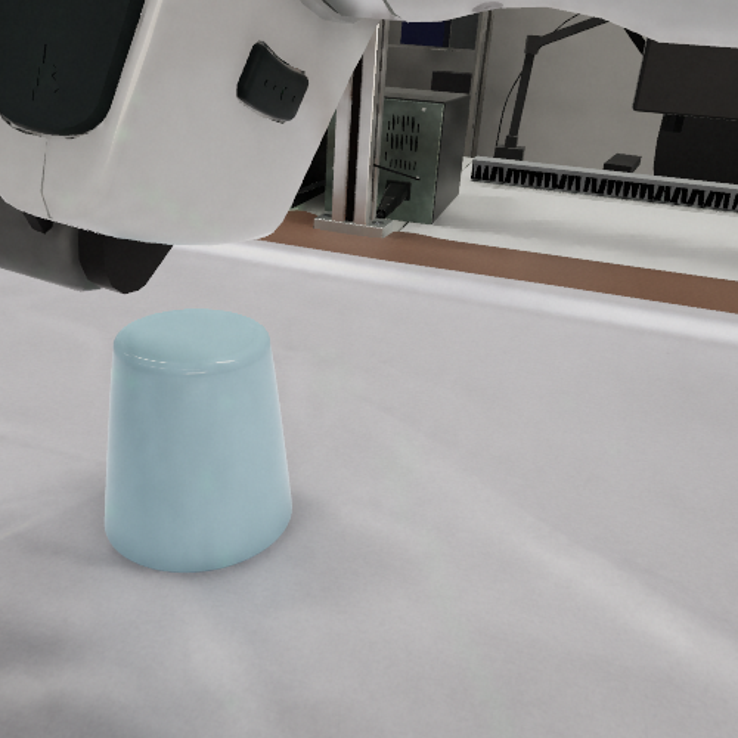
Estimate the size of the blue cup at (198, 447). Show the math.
Real size ≈ 10.3 cm
Edges: (198, 308), (198, 572)
Size in pixels = 572 − 308 = 264 px
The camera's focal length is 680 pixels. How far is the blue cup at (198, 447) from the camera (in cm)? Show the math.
Distance from the camera = focal length × real size ÷ size in pixels = 680 × 10.3 ÷ 264 = 26.5 cm
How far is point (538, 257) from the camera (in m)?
0.713
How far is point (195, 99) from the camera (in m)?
0.100
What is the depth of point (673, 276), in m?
0.683
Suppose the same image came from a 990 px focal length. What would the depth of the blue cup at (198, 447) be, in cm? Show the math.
Distance from the camera = focal length × real size ÷ size in pixels = 990 × 10.3 ÷ 264 = 38.6 cm
